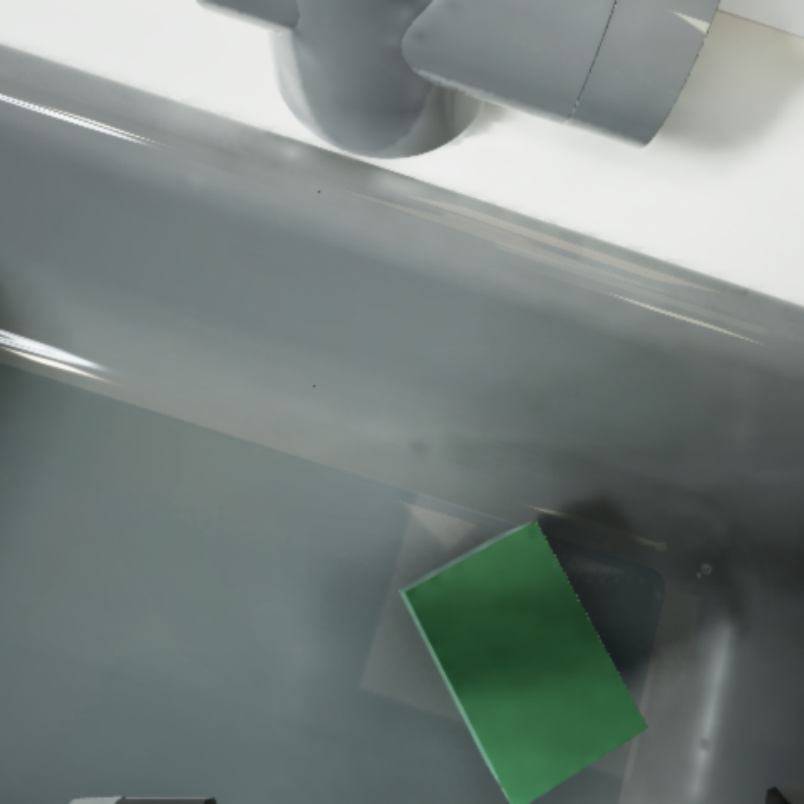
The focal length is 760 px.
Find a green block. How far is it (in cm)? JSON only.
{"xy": [493, 602], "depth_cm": 12.8}
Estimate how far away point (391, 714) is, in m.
0.157
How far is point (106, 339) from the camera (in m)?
0.163
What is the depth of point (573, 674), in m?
0.127
